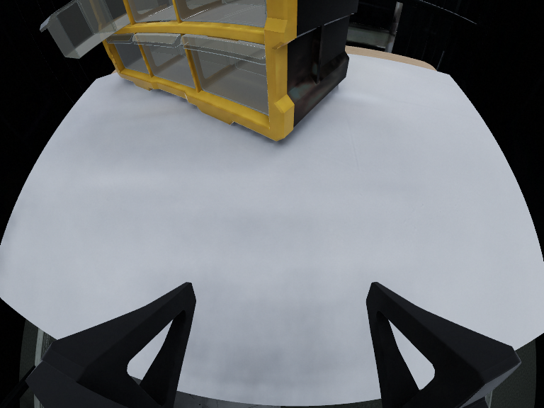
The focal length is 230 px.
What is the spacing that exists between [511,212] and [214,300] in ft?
1.16

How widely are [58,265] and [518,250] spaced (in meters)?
0.53

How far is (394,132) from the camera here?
0.25 m

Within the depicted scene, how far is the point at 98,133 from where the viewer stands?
0.28m

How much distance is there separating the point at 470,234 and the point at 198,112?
0.35 meters

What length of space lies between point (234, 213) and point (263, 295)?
0.07 m

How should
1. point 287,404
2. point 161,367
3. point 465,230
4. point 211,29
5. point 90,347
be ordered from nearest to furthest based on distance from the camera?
point 90,347, point 161,367, point 287,404, point 211,29, point 465,230

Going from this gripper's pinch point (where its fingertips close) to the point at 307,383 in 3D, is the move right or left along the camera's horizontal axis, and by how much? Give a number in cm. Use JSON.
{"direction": "right", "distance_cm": 2.2}

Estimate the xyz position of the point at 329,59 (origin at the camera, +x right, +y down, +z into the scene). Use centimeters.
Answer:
(6.6, -16.5, 22.7)

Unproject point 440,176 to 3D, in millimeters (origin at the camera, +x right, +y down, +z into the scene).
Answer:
(191, -31, 216)

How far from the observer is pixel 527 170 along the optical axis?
2.115 ft

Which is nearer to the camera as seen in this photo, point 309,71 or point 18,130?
point 309,71

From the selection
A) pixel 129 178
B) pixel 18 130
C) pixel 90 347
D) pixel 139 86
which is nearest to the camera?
pixel 90 347

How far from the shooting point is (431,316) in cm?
6.1

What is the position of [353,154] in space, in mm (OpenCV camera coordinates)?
(85, -52, 232)

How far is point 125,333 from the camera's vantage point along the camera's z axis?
55 mm

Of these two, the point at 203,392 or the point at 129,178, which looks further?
the point at 129,178

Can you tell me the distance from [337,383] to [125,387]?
0.14m

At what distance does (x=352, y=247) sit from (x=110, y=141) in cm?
32.5

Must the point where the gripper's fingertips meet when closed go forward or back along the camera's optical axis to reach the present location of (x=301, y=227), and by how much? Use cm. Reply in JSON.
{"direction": "forward", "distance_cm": 8.6}

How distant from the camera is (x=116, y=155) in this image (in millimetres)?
249

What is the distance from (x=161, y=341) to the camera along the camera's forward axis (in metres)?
0.15

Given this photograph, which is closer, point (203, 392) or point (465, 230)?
point (203, 392)

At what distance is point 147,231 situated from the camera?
19.7 cm

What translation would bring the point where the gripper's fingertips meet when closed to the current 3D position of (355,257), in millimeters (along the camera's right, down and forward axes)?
(64, -1, 71)

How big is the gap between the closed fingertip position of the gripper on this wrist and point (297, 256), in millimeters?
76

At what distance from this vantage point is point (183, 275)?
0.578 feet
